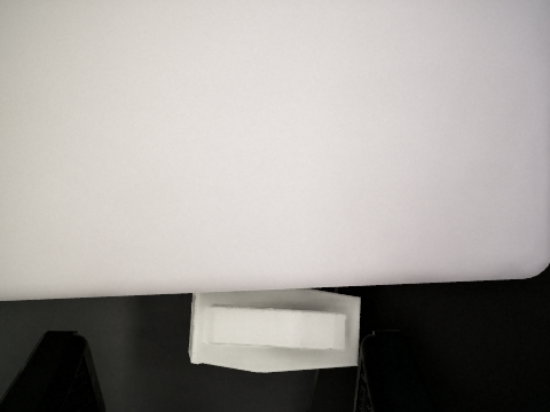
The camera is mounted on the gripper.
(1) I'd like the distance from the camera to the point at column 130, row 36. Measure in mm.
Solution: 84 mm
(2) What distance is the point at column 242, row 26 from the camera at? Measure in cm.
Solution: 8 cm
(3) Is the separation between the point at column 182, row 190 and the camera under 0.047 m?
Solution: No
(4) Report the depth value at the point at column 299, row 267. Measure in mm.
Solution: 92 mm
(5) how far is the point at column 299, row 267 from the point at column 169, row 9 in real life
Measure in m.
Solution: 0.04 m
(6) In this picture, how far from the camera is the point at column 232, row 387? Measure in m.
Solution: 0.14 m
